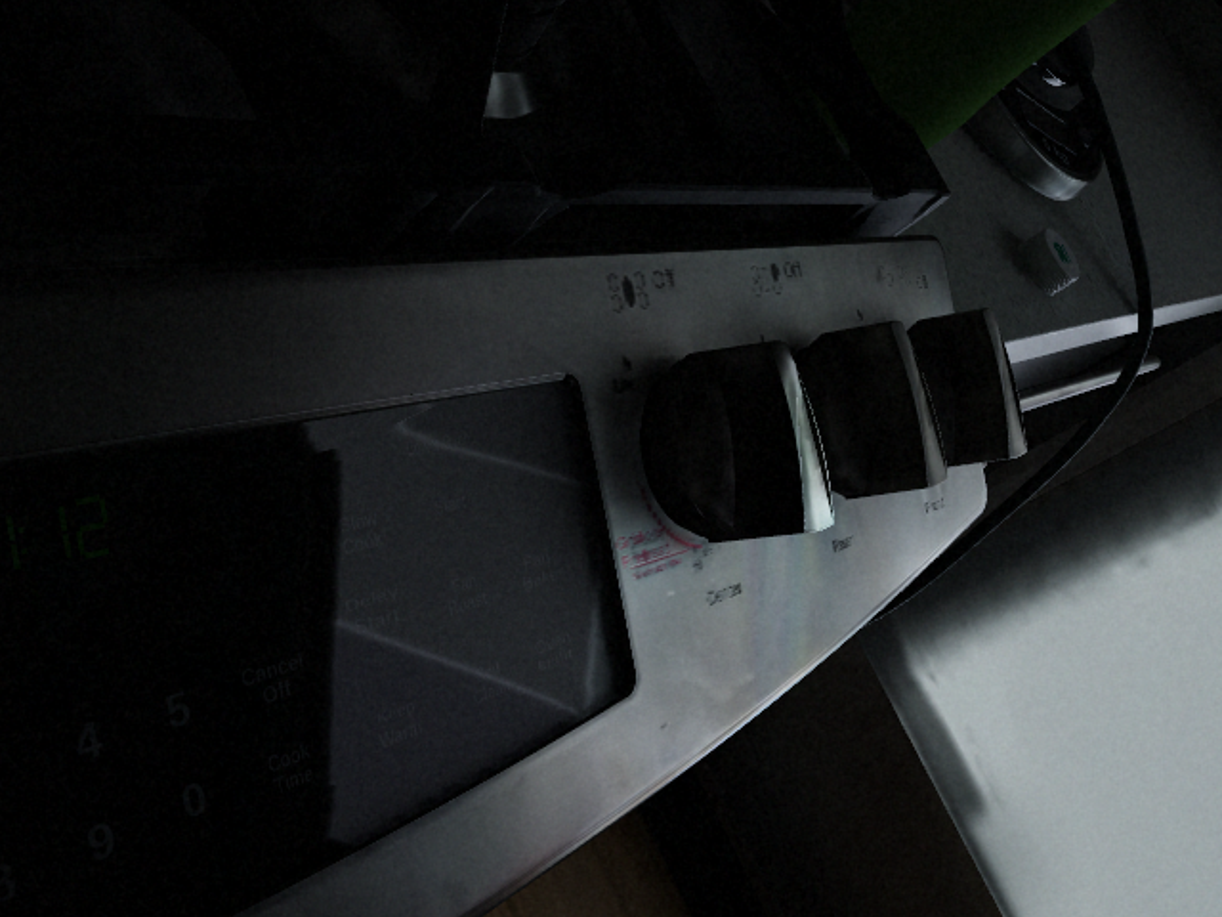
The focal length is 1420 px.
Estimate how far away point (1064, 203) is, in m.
0.791
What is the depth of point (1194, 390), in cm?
121.9
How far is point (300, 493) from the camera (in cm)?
29.1
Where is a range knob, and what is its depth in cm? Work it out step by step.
Location: (753, 463)
Edge pixels: (717, 349), (745, 538)
Span in pixels = sqrt((745 - 717)^2 + (538 - 349)^2) = 191 px
Actual span: about 5.1 cm
Depth = focal length * actual span / span in pixels = 1420 * 5.1 / 191 = 37.9 cm
